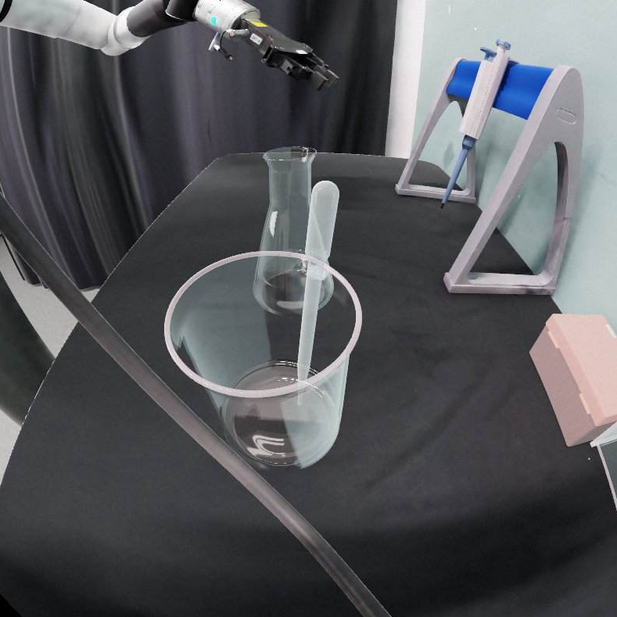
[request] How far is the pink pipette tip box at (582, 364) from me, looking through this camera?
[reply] 180mm
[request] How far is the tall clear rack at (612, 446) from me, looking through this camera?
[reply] 158mm
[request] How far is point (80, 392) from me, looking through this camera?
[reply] 232mm
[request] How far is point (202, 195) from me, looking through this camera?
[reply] 543mm
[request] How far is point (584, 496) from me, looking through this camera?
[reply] 145mm
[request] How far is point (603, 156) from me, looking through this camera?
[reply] 199mm
